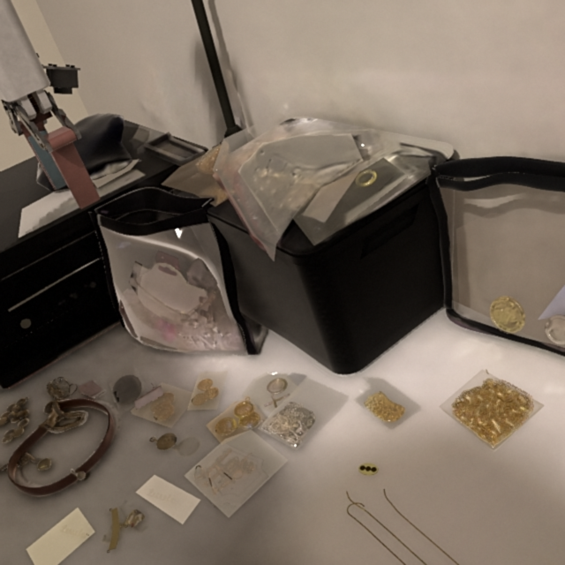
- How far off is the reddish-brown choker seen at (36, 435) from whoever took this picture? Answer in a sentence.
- I'd estimate 64.0 cm.
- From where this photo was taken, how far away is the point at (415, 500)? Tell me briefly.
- About 46.3 cm from the camera.
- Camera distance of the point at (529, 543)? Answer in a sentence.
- It's 41.3 cm away.
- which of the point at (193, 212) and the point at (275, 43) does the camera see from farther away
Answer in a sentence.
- That's the point at (275, 43).
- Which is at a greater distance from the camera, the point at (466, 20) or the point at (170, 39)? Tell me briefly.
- The point at (170, 39), I'd say.
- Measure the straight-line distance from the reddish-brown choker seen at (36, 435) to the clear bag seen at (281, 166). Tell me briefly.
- Estimated: 39.0 cm.
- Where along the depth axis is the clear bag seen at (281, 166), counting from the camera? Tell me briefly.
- Maybe 55.5 cm.
